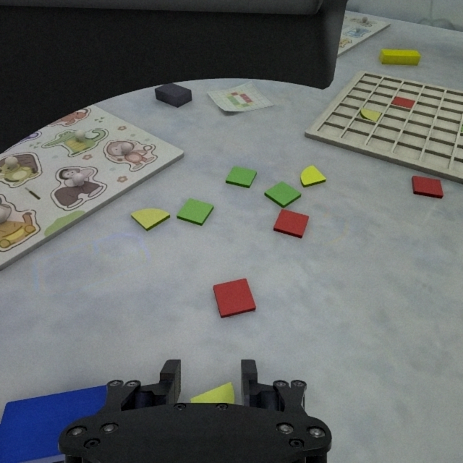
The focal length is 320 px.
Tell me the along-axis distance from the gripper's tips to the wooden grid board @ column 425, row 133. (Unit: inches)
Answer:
8.0
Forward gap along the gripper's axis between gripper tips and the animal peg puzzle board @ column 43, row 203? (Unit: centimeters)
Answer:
11.9
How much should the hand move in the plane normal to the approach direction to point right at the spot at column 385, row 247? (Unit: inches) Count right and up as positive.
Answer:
(5.5, 2.7)
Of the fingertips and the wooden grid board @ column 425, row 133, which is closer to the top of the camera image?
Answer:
The wooden grid board @ column 425, row 133.
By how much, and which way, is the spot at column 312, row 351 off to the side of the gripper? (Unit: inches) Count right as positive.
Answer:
2.5
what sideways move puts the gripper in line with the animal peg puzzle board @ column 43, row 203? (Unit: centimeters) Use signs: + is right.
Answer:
-16.3
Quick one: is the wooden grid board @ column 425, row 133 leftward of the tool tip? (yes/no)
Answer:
No.
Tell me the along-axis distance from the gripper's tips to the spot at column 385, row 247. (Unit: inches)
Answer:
3.5
